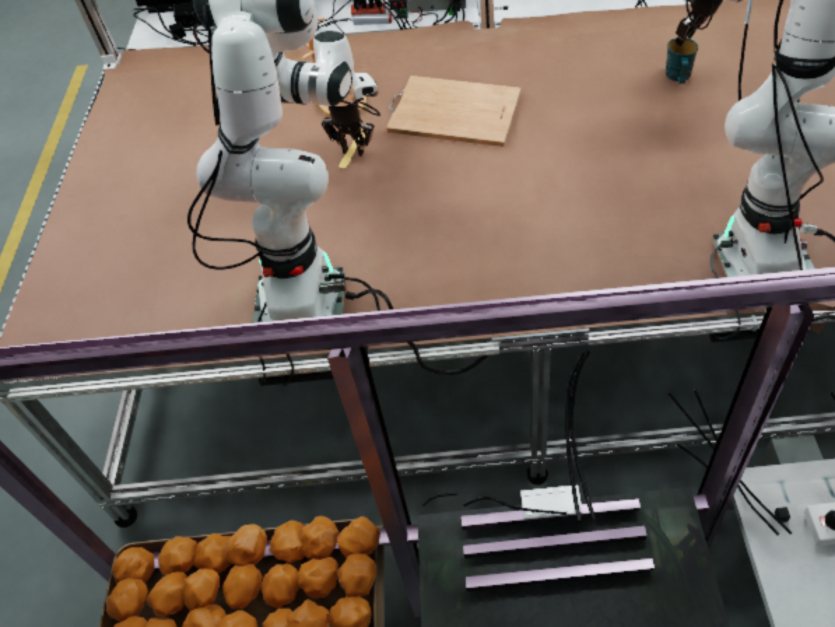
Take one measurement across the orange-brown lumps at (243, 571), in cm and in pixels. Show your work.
Real size: about 54.7 cm
Edges: (111, 571), (376, 571)
Size in pixels = 376 - 111 = 265 px
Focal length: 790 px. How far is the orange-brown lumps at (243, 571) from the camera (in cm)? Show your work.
Depth = focal length * real size / size in pixels = 790 * 54.7 / 265 = 163.1 cm
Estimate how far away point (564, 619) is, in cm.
156.5
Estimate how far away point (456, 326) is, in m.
1.151
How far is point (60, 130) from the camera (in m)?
3.382
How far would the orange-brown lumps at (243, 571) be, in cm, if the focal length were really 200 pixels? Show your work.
Depth = focal length * real size / size in pixels = 200 * 54.7 / 265 = 41.3 cm
